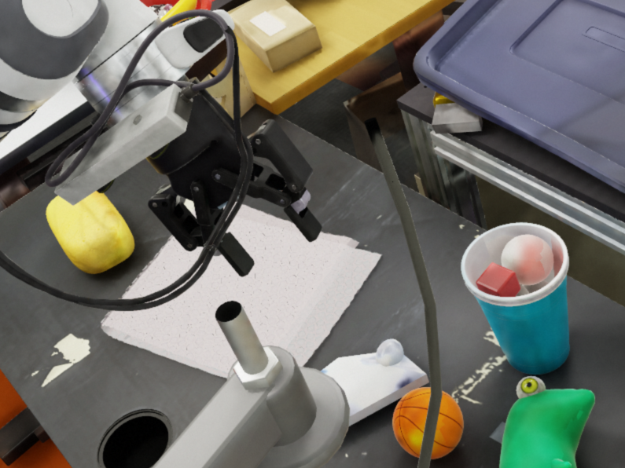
sensor-to-surface at (264, 10) distance (m)	1.444
the small tan cardboard box @ (294, 37) camera range (m)	1.363
the teal cup @ (536, 348) range from camera (m)	0.869
the dark blue plastic bin lid @ (612, 50) camera distance (m)	0.999
the surface at (201, 162) to the small tan cardboard box @ (294, 37) straight line (m)	0.615
the yellow sponge @ (98, 227) depth from viewpoint (m)	1.170
the surface at (201, 162) observed depth (m)	0.793
